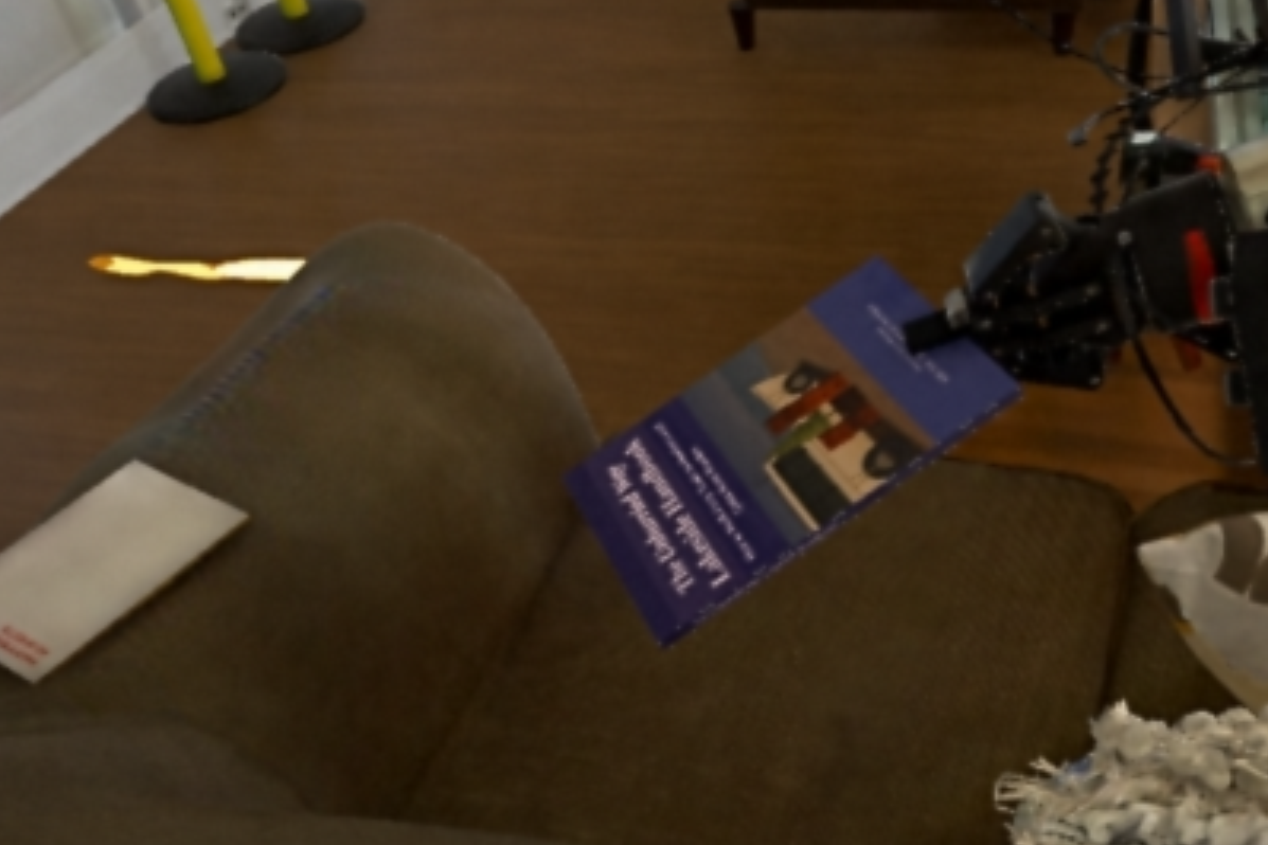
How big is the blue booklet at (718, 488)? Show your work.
Actual size ~ 19.8 cm
Edge pixels: (613, 563), (908, 355)
Apparent size = sqrt((908 - 613)**2 + (563 - 355)**2) = 361 px
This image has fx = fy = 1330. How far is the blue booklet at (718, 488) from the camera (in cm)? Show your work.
Depth = focal length * actual size / apparent size = 1330 * 19.8 / 361 = 72.9 cm
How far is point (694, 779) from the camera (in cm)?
107.7
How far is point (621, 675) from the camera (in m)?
1.16
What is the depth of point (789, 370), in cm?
76.2
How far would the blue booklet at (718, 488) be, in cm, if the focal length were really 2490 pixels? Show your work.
Depth = focal length * actual size / apparent size = 2490 * 19.8 / 361 = 136.6 cm
